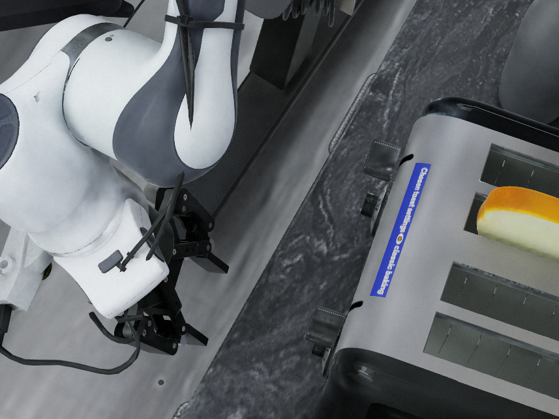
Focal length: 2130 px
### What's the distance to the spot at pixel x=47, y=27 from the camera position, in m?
2.98m

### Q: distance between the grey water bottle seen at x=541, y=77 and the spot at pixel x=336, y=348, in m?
0.34m

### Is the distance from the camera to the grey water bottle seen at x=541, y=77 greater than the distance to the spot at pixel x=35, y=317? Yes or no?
no

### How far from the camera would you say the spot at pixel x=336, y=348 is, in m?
1.75m

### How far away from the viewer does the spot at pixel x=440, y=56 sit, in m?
2.03m

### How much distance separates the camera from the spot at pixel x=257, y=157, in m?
2.85m

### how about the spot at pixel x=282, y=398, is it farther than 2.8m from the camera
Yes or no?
no

